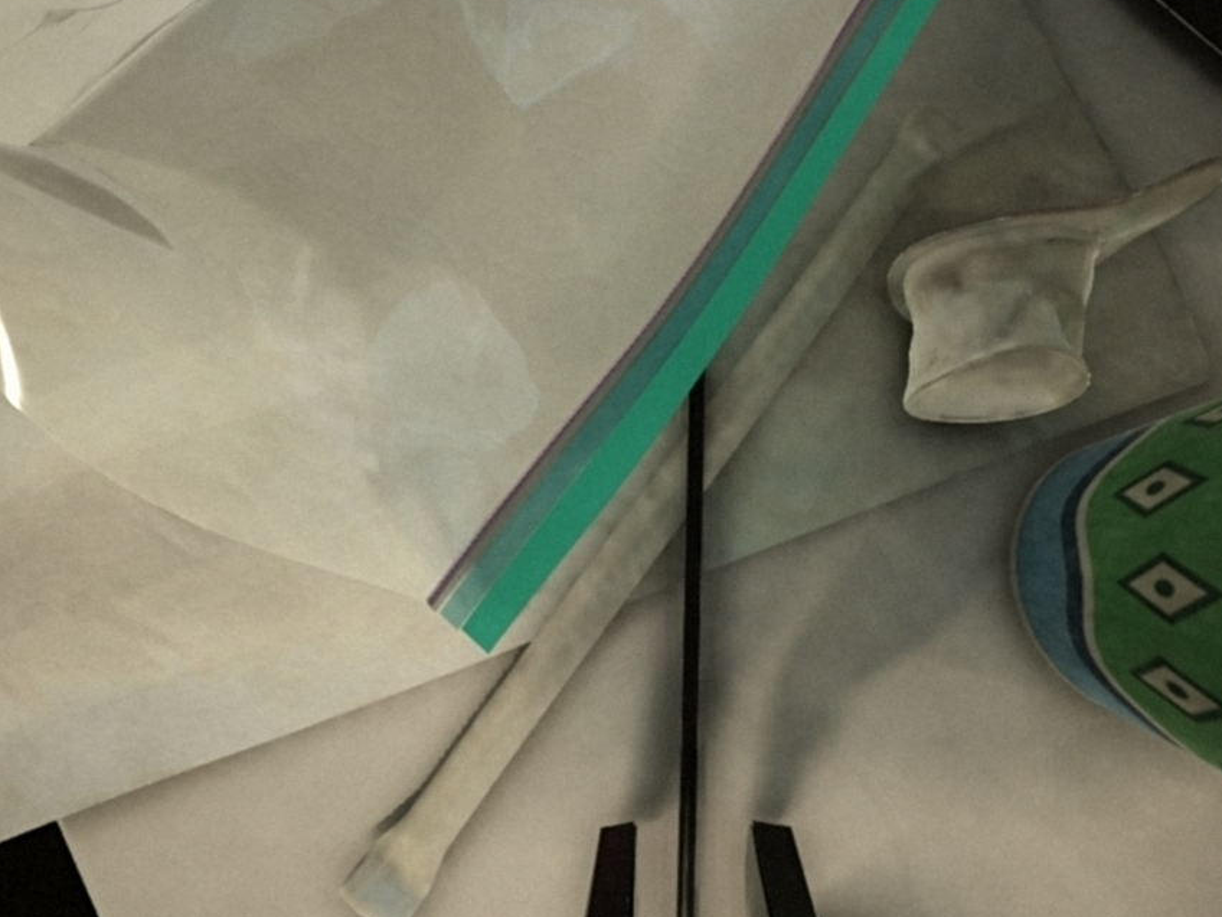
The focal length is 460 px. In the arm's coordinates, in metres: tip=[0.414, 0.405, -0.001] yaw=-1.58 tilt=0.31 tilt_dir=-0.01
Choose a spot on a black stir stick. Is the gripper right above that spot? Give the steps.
Black stir stick: pixel (695, 512)
Spot straight below the gripper: (692, 838)
Offset right in the picture ≈ 0.000 m
Offset up in the picture ≈ 0.062 m
Picture right, in the arm's axes = (cos(yaw), sin(yaw)) = (cos(-1.58), sin(-1.58)) = (-0.009, -1.000)
Picture up, in the arm's axes = (-sin(yaw), cos(yaw)) = (1.000, -0.009)
Move = offset right × picture right + offset up × picture up = 0.000 × (-0.009, -1.000) + 0.062 × (1.000, -0.009) = (0.062, -0.001) m
Target = tip + move = (0.414, 0.405) + (0.062, -0.001) = (0.476, 0.404) m
Length of the move = √(0.062² + (-0.001)²) = 0.062 m
Lined up (within 0.02 m)? 0.062 ≥ 0.02, so no
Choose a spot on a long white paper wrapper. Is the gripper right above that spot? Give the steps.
Long white paper wrapper: pixel (409, 877)
Spot straight below the gripper: (692, 838)
Offset right in the picture ≈ -0.054 m
Offset up in the picture ≈ -0.007 m
Picture right, in the arm's axes = (cos(yaw), sin(yaw)) = (cos(-1.58), sin(-1.58)) = (-0.009, -1.000)
Picture up, in the arm's axes = (-sin(yaw), cos(yaw)) = (1.000, -0.009)
Move = offset right × picture right + offset up × picture up = -0.054 × (-0.009, -1.000) + (-0.007) × (1.000, -0.009) = (-0.007, 0.054) m
Target = tip + move = (0.414, 0.405) + (-0.007, 0.054) = (0.407, 0.459) m
Length of the move = √((-0.007)² + 0.054²) = 0.054 m
Lined up (within 0.02 m)? 0.054 ≥ 0.02, so no
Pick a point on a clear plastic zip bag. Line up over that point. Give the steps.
Clear plastic zip bag: pixel (526, 65)
Spot straight below the gripper: (692, 838)
Offset right in the picture ≈ -0.026 m
Offset up in the picture ≈ 0.129 m
Picture right, in the arm's axes = (cos(yaw), sin(yaw)) = (cos(-1.58), sin(-1.58)) = (-0.009, -1.000)
Picture up, in the arm's axes = (-sin(yaw), cos(yaw)) = (1.000, -0.009)
Move = offset right × picture right + offset up × picture up = -0.026 × (-0.009, -1.000) + 0.129 × (1.000, -0.009) = (0.129, 0.025) m
Target = tip + move = (0.414, 0.405) + (0.129, 0.025) = (0.543, 0.430) m
Length of the move = √(0.129² + 0.025²) = 0.131 m
Lined up already (within 0.02 m)? 0.131 ≥ 0.02, so no
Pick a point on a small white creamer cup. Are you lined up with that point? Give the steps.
Small white creamer cup: pixel (973, 313)
Spot straight below the gripper: (692, 838)
Offset right in the picture ≈ 0.045 m
Offset up in the picture ≈ 0.092 m
Picture right, in the arm's axes = (cos(yaw), sin(yaw)) = (cos(-1.58), sin(-1.58)) = (-0.009, -1.000)
Picture up, in the arm's axes = (-sin(yaw), cos(yaw)) = (1.000, -0.009)
Move = offset right × picture right + offset up × picture up = 0.045 × (-0.009, -1.000) + 0.092 × (1.000, -0.009) = (0.092, -0.046) m
Target = tip + move = (0.414, 0.405) + (0.092, -0.046) = (0.506, 0.359) m
Length of the move = √(0.092² + (-0.046)²) = 0.103 m
Lined up (within 0.02 m)? 0.103 ≥ 0.02, so no
